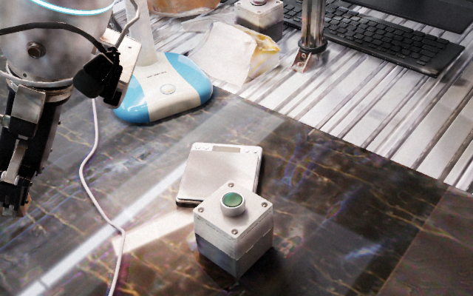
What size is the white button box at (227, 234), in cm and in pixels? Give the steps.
True size ≈ 9.9 cm
Endpoints: (210, 259), (256, 194)
Size in the image = √((256 − 210)² + (259 − 194)²) = 80 px
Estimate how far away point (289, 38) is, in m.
1.069
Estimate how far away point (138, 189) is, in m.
0.763
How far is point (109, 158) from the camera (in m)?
0.815
